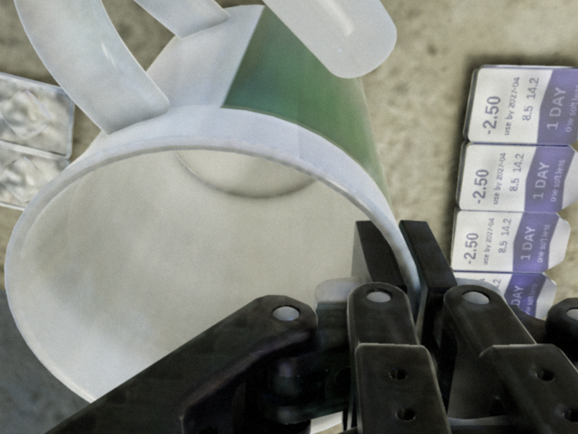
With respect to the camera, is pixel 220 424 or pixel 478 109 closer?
pixel 220 424

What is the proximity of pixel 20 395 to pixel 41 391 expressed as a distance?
1.0cm

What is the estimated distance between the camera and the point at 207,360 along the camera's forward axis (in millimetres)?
109

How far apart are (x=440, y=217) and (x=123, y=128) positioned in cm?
17.2

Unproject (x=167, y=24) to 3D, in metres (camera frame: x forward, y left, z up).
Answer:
(0.190, 0.034, 0.054)

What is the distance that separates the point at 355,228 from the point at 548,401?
7.9 cm

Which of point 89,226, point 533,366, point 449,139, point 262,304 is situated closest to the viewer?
point 533,366

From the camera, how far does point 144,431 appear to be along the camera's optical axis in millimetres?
93

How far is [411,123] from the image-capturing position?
0.258m

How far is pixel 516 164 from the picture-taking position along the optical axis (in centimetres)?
25.1

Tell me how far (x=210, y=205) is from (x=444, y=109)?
0.311ft

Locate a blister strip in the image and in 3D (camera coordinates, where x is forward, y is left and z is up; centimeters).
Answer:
(513,207), at (26.1, -8.7, 0.4)

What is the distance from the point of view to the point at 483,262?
0.276 meters

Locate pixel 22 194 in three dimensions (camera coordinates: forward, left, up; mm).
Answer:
(279, 110, 9)

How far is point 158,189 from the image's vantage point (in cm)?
22.8

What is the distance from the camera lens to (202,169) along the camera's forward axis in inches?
9.75

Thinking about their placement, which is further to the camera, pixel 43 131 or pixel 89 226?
pixel 43 131

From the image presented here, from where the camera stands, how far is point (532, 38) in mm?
236
